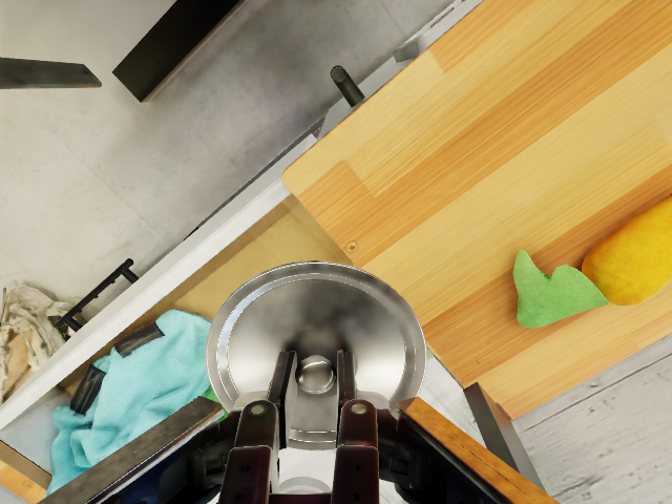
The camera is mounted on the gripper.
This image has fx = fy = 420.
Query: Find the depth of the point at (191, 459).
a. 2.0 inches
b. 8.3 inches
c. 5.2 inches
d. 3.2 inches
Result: c.
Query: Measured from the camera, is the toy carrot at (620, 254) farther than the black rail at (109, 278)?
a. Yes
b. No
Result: b.
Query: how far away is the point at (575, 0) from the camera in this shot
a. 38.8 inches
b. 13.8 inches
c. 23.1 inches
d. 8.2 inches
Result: d.
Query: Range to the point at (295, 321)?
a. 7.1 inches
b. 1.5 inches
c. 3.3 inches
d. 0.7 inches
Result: a.
